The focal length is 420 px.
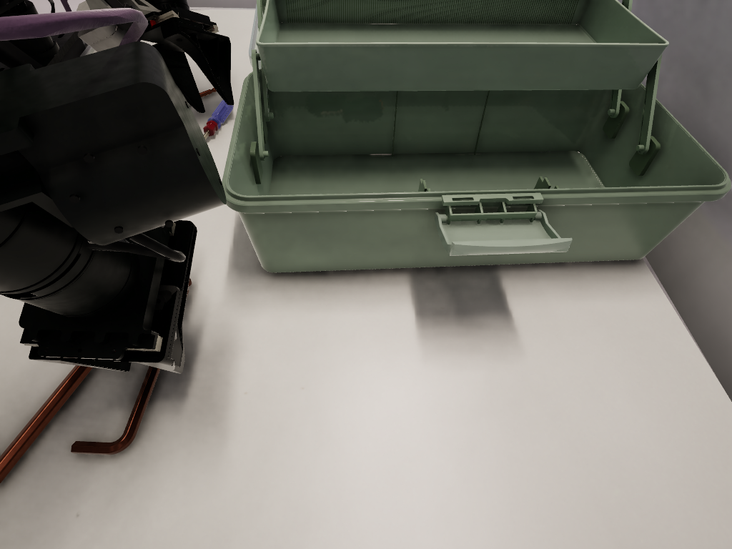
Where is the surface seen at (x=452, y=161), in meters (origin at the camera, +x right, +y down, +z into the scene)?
(0.109, -0.141, 0.529)

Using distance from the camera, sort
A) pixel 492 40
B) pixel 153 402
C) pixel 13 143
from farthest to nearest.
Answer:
pixel 492 40
pixel 153 402
pixel 13 143

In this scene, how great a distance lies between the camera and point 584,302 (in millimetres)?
408

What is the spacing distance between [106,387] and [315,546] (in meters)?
0.206

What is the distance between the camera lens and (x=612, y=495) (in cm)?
30.3

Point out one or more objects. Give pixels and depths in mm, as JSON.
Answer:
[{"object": "blue screwdriver", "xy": [211, 128], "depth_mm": 544}, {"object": "brown thick hex key", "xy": [63, 389], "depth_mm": 327}]

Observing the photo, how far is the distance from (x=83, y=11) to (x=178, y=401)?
0.275 m

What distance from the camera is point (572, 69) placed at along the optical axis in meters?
0.404

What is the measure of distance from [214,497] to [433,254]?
267mm

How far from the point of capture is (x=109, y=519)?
0.930ft

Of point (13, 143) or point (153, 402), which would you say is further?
point (153, 402)

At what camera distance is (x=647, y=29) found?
414 millimetres

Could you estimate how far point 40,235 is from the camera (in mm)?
183

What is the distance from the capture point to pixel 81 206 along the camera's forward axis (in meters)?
0.170

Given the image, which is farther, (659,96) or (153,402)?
(659,96)

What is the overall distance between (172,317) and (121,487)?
0.434 ft

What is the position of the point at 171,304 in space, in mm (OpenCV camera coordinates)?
(-126, 20, 274)

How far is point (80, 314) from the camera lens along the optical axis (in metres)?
0.243
